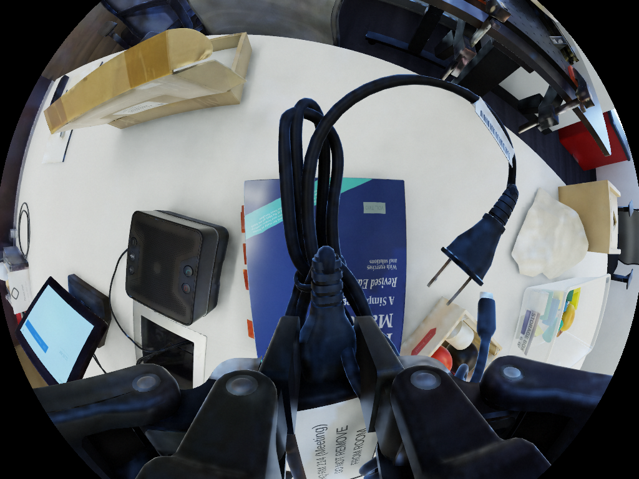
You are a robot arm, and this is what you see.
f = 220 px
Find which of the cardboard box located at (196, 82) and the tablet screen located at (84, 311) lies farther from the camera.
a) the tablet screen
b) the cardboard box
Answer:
a
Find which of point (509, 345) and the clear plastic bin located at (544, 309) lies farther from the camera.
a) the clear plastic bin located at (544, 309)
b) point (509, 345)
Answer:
b
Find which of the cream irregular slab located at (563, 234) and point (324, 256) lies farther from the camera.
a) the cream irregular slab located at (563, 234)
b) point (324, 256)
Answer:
a
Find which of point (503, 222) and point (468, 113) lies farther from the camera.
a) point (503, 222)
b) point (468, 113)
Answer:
b
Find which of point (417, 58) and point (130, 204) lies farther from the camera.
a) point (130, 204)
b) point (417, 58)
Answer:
b
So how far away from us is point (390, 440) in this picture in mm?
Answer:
30 mm
